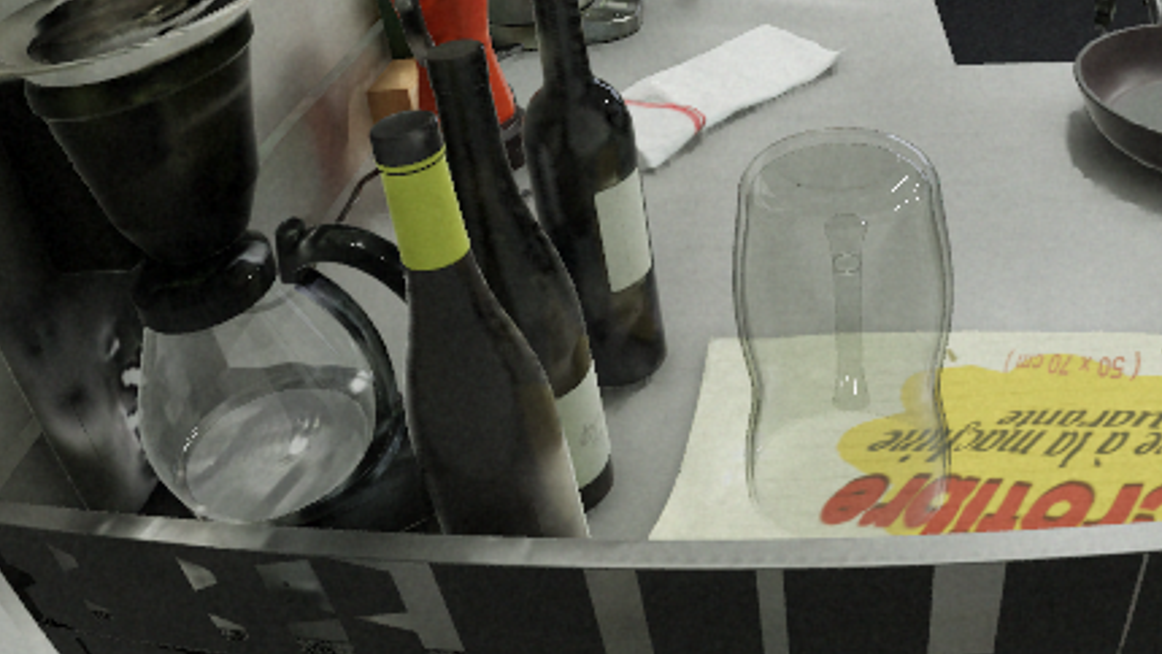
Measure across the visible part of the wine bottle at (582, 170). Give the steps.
Real size ≈ 7.1 cm
Opposite edges: (530, 179), (640, 161)
Apparent size = sqrt((640 - 530)^2 + (179 - 161)^2) = 111 px
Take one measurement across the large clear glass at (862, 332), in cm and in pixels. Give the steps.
Real size ≈ 11.0 cm
Opposite edges: (737, 332), (947, 332)
Apparent size = 947 - 737 = 210 px
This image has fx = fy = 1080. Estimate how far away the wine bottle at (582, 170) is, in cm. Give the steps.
Distance = focal length * real size / apparent size = 1080 * 7.1 / 111 = 69.1 cm
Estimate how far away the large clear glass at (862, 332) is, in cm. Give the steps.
Distance = focal length * real size / apparent size = 1080 * 11.0 / 210 = 56.6 cm
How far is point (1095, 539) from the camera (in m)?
0.463
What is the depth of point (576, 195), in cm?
66.9
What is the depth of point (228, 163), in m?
0.530
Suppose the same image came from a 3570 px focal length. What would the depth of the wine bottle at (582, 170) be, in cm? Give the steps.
Distance = focal length * real size / apparent size = 3570 * 7.1 / 111 = 228.4 cm
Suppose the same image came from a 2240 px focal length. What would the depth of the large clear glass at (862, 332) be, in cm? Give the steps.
Distance = focal length * real size / apparent size = 2240 * 11.0 / 210 = 117.3 cm
